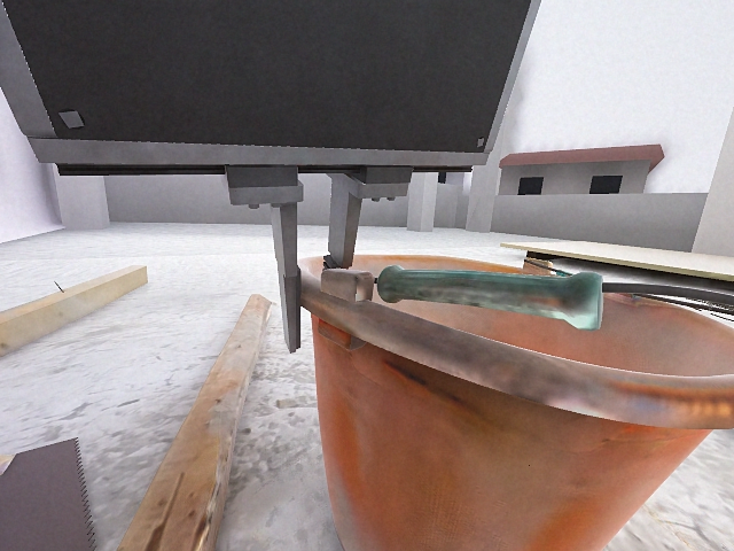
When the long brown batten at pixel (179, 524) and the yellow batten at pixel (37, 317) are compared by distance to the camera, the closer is the long brown batten.
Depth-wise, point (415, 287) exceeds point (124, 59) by 0.04 m.
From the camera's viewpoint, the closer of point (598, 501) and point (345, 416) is point (598, 501).
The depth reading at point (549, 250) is 1.69 m.
